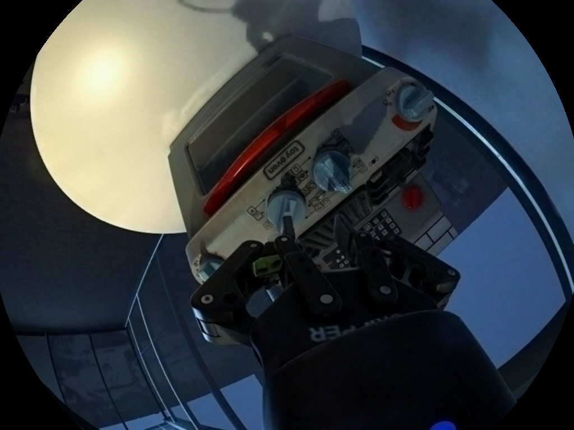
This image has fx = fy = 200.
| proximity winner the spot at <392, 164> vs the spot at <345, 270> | The spot at <345, 270> |
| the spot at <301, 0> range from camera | 0.263 m |
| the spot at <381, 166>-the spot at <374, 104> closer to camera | The spot at <374, 104> |
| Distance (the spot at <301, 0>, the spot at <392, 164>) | 0.409 m |
